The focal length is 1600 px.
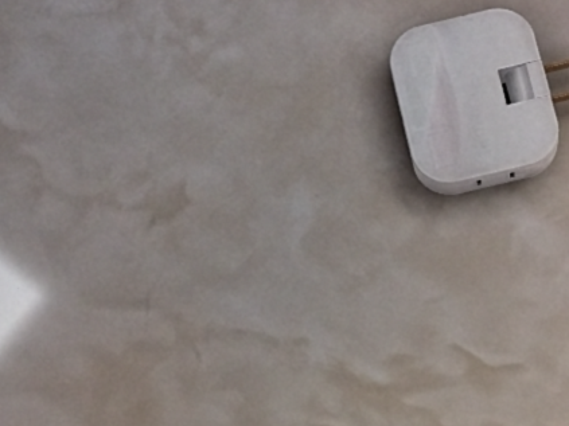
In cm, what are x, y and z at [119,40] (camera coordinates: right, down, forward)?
(-6.7, -7.0, 64.9)

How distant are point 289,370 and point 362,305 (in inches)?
1.44

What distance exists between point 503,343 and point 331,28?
14.4cm

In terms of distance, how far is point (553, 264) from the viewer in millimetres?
600

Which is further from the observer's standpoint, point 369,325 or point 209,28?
point 209,28

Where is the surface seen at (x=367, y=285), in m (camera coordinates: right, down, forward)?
(0.032, 0.028, 0.607)

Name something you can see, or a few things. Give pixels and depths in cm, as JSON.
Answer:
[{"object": "white plug adapter", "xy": [484, 141], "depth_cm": 59.8}]

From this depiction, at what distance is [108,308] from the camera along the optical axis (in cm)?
62.0

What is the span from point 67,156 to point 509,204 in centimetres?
17.5

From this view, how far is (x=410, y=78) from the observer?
0.609 meters

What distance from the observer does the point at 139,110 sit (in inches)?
25.19

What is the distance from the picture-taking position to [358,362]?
1.969 ft

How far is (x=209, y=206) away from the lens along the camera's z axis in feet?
2.050

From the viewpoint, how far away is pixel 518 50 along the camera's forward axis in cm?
60.6

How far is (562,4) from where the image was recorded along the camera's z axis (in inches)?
24.67

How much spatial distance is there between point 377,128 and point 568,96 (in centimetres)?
7.5
